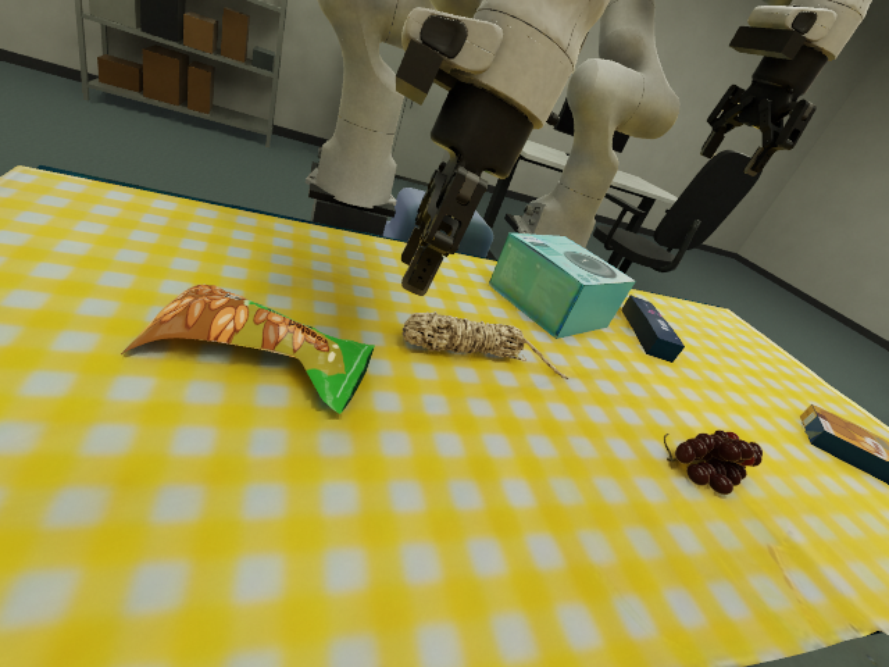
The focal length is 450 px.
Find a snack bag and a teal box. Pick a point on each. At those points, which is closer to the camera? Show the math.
Snack bag: pixel (211, 310), depth ≈ 40.4 cm
Teal box: pixel (527, 278), depth ≈ 71.2 cm
Comparison: 40.4 < 71.2
Closer to the camera: snack bag
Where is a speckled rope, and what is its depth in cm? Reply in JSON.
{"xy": [452, 338], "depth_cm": 53.5}
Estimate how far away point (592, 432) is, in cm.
51.9
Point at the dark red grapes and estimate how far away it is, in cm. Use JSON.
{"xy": [727, 468], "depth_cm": 51.7}
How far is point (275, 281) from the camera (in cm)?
57.0
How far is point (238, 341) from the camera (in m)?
0.41
